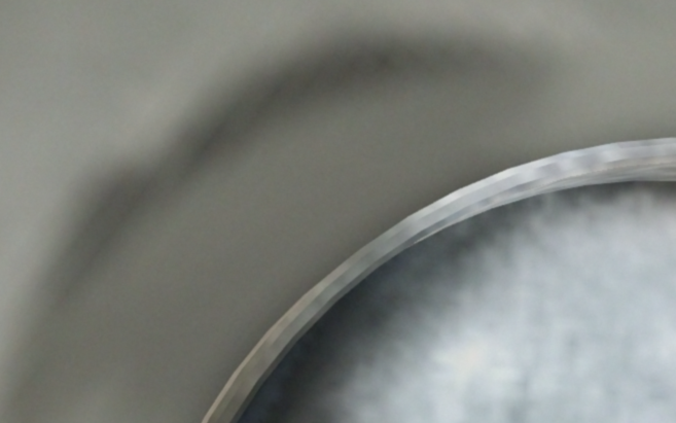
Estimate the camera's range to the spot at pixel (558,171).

11.4 cm

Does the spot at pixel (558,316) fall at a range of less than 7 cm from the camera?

no

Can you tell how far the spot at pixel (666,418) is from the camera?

12.4 cm

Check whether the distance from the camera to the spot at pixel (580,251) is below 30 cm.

yes

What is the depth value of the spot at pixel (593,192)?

12.6 cm

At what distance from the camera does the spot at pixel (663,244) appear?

12.6 cm

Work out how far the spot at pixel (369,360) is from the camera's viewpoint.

12.1 cm

